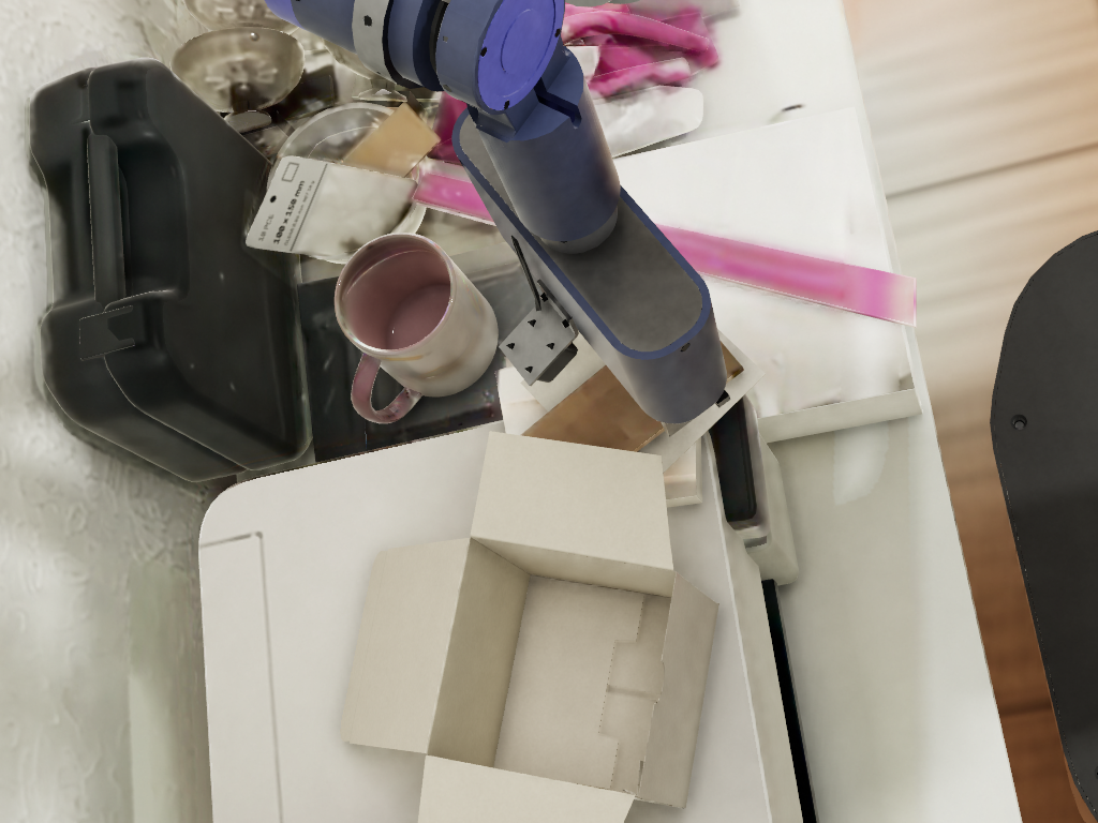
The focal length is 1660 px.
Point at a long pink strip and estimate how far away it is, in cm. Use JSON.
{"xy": [896, 301], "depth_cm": 103.4}
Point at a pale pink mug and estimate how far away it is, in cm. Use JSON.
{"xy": [417, 339], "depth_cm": 112.6}
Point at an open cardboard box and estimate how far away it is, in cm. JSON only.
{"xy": [578, 602], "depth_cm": 91.3}
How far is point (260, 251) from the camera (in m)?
1.172
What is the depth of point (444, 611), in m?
0.840
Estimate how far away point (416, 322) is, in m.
1.130
